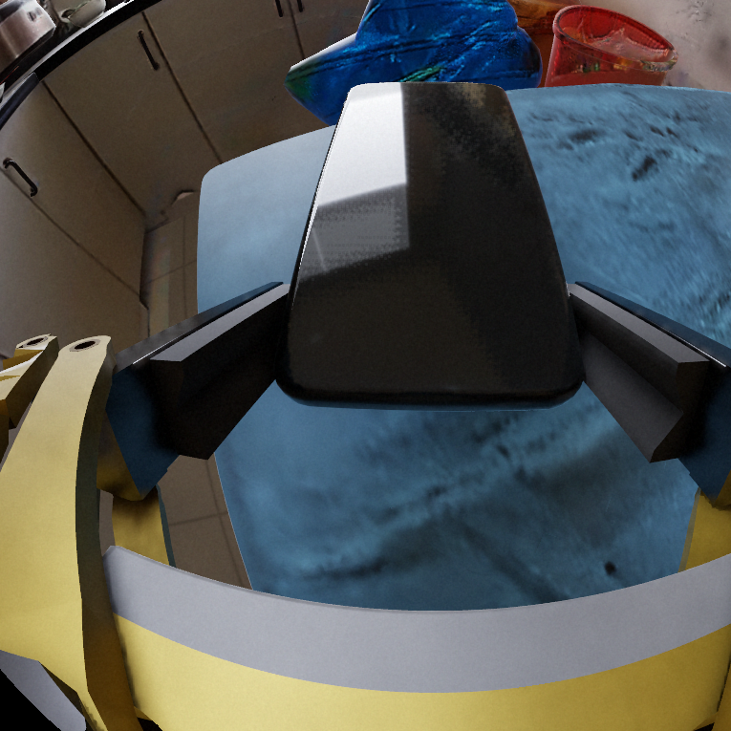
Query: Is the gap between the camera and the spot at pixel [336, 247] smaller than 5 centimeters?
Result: No
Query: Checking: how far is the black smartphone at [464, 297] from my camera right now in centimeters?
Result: Around 9.4 centimeters
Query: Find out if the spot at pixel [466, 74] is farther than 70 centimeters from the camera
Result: No
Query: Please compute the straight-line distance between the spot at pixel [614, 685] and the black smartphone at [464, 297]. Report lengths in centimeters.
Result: Around 9.2 centimeters
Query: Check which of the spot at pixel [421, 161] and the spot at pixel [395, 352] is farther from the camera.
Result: The spot at pixel [421, 161]
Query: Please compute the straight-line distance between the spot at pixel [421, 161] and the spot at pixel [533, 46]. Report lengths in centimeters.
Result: Around 68.2 centimeters
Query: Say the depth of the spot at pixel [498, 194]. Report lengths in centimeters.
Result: Around 10.8 centimeters
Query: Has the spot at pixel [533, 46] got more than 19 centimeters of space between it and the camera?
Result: Yes
